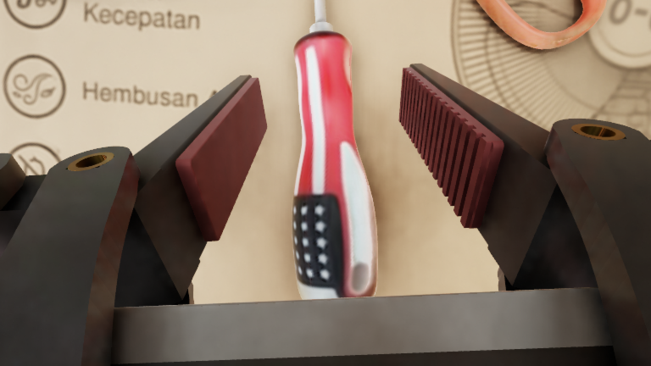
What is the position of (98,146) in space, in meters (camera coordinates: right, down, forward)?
(-0.130, -0.021, 0.168)

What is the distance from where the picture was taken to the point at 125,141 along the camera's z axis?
0.548 ft

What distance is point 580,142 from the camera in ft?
0.129

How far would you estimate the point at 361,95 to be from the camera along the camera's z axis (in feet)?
0.533

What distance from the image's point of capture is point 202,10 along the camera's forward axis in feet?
0.528

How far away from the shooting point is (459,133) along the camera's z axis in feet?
0.218

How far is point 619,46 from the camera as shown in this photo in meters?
0.158

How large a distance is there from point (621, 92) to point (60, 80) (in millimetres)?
313

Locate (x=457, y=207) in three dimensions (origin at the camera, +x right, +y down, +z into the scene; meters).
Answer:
(0.031, 0.006, 0.069)

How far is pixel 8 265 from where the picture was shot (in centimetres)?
2.7

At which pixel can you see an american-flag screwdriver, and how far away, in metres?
[338, 226], 0.127 metres

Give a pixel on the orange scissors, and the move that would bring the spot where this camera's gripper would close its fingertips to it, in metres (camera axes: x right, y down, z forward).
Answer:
(506, 17), offset (0.089, -0.049, 0.027)

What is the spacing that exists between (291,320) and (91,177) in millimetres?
35

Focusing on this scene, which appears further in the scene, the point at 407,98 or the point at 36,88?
the point at 36,88

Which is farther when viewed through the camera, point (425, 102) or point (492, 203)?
point (425, 102)

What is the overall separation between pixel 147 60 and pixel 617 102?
0.261m

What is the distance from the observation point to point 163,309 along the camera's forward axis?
0.027m

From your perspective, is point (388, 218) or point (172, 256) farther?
point (388, 218)

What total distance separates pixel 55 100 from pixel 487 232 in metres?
0.223
